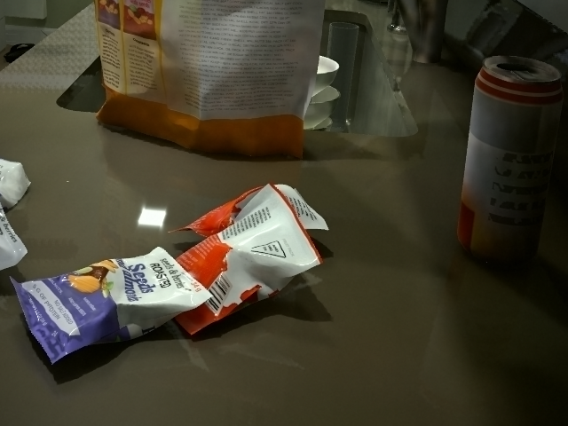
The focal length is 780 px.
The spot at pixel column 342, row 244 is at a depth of 58.7 cm.
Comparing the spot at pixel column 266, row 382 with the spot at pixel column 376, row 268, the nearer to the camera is the spot at pixel column 266, row 382.
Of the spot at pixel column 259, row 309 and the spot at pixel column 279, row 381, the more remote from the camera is the spot at pixel column 259, row 309.
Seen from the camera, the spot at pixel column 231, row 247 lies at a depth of 48.5 cm.
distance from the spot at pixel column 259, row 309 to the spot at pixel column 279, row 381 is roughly 7.4 cm
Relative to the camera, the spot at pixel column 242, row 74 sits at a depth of 68.1 cm.
